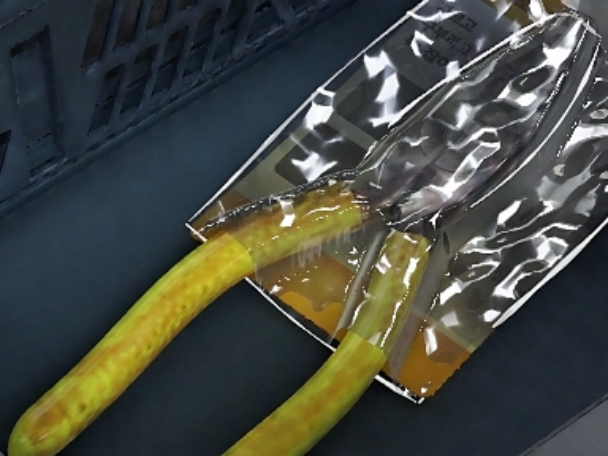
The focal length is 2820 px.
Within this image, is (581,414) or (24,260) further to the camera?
(24,260)

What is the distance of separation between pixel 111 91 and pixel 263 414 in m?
0.085

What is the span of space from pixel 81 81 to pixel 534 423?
0.123m

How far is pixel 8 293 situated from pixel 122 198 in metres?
0.035

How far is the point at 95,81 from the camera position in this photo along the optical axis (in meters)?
0.617

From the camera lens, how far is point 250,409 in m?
0.607

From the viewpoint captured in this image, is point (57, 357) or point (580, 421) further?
point (57, 357)

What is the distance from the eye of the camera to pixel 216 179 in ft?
2.099

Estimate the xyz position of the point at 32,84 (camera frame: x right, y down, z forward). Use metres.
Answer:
(-0.059, -0.031, 0.611)

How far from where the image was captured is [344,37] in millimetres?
662

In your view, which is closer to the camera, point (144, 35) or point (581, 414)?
point (581, 414)

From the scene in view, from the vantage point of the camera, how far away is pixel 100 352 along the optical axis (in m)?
0.597

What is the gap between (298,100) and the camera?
652mm

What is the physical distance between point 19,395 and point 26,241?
0.130 ft

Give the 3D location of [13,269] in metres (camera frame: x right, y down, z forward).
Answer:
(-0.065, 0.009, 0.627)

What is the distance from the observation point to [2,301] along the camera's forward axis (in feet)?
2.042

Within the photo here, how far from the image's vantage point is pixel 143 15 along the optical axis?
61.1 cm
